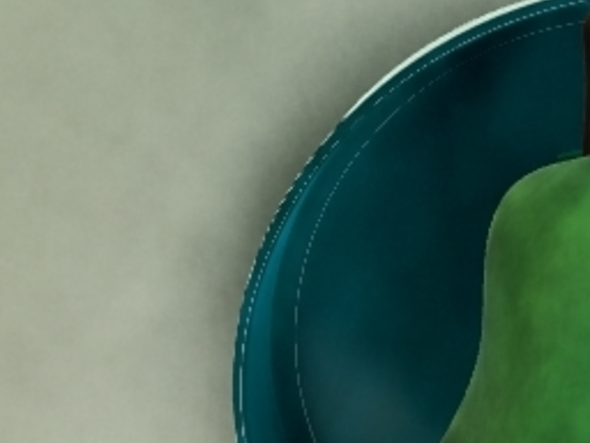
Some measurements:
Looking at this photo, what's the depth of the spot at pixel (584, 374)? Use a full sentence. The spot at pixel (584, 374) appears at a camera distance of 133mm.
depth of the spot at pixel (254, 432)
Use a full sentence. The photo places the spot at pixel (254, 432) at a depth of 191mm.
In terms of distance to the camera, which is greater: the spot at pixel (404, 331) or the spot at pixel (494, 328)? Use a full sentence. Of the spot at pixel (404, 331) and the spot at pixel (494, 328), the more distant from the viewpoint is the spot at pixel (404, 331).
Determine the distance from the spot at pixel (404, 331) to the spot at pixel (289, 254). Use a full sentence. A straight line from the spot at pixel (404, 331) to the spot at pixel (289, 254) would be 22mm long.
Guess how far the spot at pixel (1, 319) is from the lens. Use a full sentence. In this image, the depth of the spot at pixel (1, 319) is roughly 217mm.
What is the distance between the camera and the spot at pixel (289, 254)? Tell me briefly. The depth of the spot at pixel (289, 254) is 206mm.
What depth would a depth sensor at the camera report for the spot at pixel (369, 164)? Use a full sentence. Along the camera's viewing axis, the spot at pixel (369, 164) is 204mm out.
